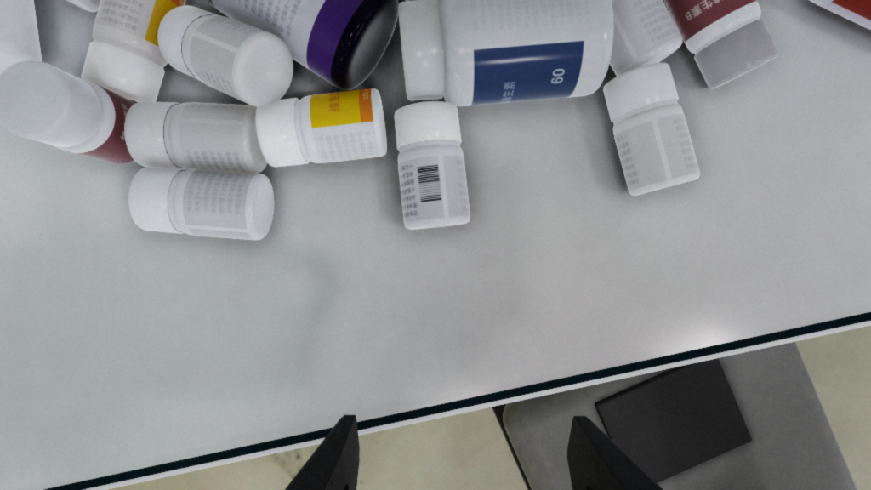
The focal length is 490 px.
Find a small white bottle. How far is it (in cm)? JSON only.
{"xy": [247, 67], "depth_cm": 19.3}
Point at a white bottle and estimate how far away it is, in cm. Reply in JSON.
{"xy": [436, 179], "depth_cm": 20.8}
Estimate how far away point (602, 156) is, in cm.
23.9
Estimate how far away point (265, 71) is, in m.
0.20
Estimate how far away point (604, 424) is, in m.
0.73
